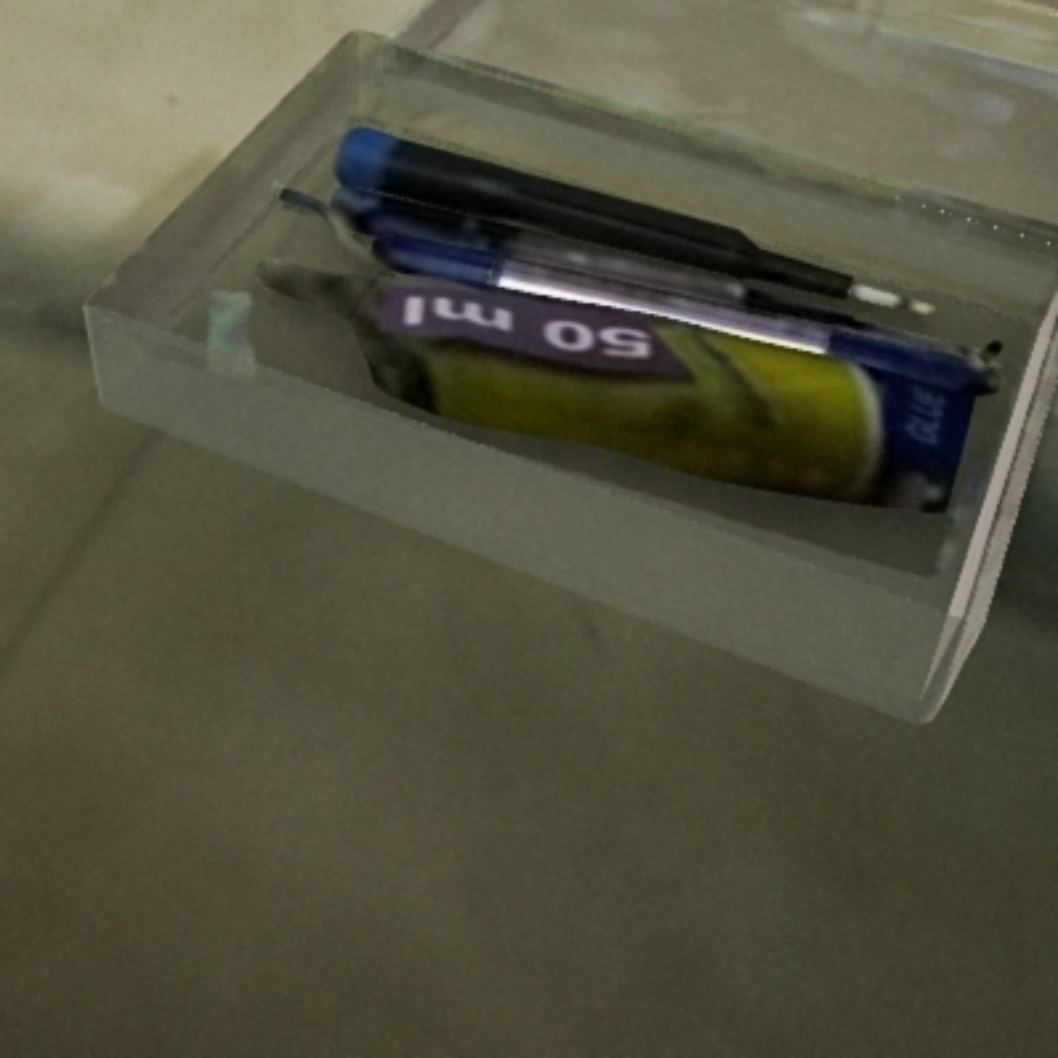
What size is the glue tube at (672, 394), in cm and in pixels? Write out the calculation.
True span ≈ 12.5 cm
Edges: (338, 318), (962, 460)
Span in the image = √((962 − 338)² + (460 − 318)²) = 640 px
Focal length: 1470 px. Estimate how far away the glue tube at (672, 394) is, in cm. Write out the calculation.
Distance from the camera = focal length × true span / span in the image = 1470 × 12.5 / 640 = 28.7 cm
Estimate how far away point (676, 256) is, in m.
0.317
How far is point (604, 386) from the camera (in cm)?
28.7
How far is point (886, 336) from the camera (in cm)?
30.3
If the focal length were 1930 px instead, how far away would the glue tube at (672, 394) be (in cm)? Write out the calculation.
Distance from the camera = focal length × true span / span in the image = 1930 × 12.5 / 640 = 37.7 cm
